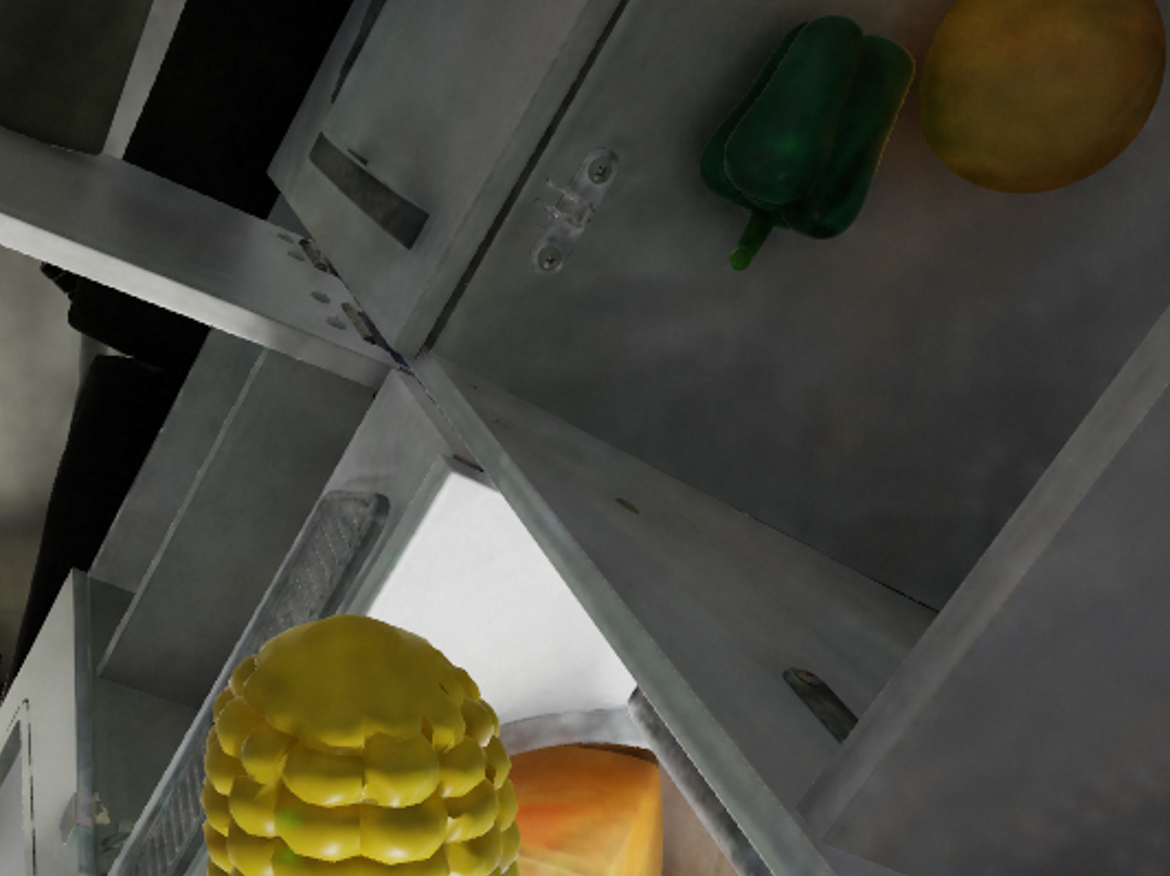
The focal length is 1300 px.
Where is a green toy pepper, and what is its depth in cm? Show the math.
Location: (822, 181)
Opposite edges: (731, 111), (871, 184)
Size in the image = sqrt((871 - 731)**2 + (184 - 111)**2) = 158 px
Real size ~ 4.7 cm
Distance from the camera = focal length * real size / size in the image = 1300 * 4.7 / 158 = 38.7 cm
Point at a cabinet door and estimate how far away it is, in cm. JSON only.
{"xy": [135, 225], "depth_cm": 44.3}
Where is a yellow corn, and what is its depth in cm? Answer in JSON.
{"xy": [321, 734], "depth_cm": 11.6}
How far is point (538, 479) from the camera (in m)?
0.336
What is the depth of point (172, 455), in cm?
71.9
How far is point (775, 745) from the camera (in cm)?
24.1
